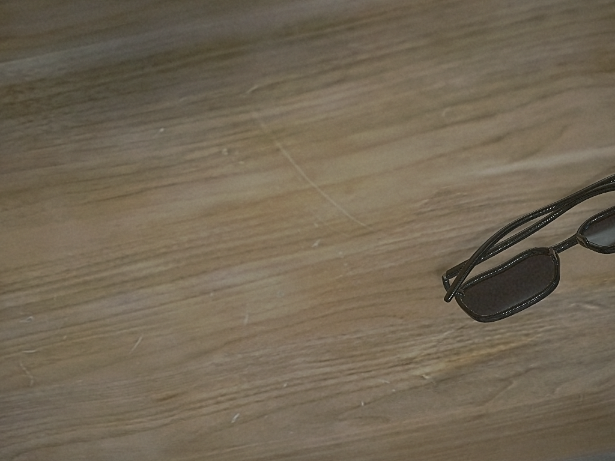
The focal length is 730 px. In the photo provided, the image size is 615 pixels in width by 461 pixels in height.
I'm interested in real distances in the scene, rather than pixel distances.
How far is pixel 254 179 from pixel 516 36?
0.489 ft

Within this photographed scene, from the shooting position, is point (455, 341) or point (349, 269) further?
point (455, 341)

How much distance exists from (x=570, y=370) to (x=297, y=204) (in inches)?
8.37

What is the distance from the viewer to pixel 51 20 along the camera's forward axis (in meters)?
0.340

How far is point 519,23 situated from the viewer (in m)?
0.349

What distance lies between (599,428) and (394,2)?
0.324m

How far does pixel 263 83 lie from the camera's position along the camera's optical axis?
360 millimetres

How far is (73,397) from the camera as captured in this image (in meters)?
0.461

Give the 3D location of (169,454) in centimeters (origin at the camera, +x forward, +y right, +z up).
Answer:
(49.1, -9.3, -15.1)

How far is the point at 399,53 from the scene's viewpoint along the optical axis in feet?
1.162

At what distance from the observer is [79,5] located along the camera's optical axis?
337 millimetres

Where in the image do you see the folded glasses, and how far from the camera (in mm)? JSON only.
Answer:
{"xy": [483, 296], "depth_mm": 407}

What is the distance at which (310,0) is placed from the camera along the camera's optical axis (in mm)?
340

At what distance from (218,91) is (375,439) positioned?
261 millimetres

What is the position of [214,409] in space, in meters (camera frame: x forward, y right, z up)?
(0.471, -0.060, -0.115)

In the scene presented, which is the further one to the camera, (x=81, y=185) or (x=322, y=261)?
(x=322, y=261)

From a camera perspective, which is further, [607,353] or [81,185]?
[607,353]

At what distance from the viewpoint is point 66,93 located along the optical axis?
359 millimetres
